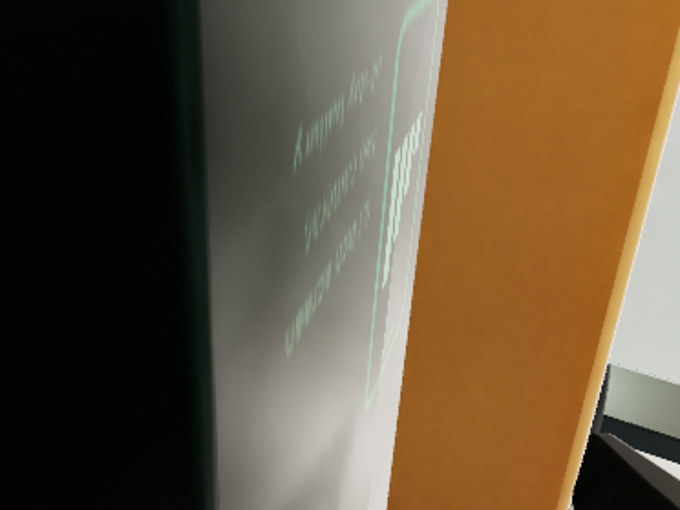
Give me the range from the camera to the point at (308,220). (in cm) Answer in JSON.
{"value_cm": 7}

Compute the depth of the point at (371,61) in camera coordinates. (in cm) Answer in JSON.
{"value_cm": 8}

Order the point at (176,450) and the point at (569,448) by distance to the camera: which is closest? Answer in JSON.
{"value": "point at (176,450)"}

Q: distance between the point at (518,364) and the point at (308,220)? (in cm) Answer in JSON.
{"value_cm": 20}

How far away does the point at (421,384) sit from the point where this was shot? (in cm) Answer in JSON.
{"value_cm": 27}

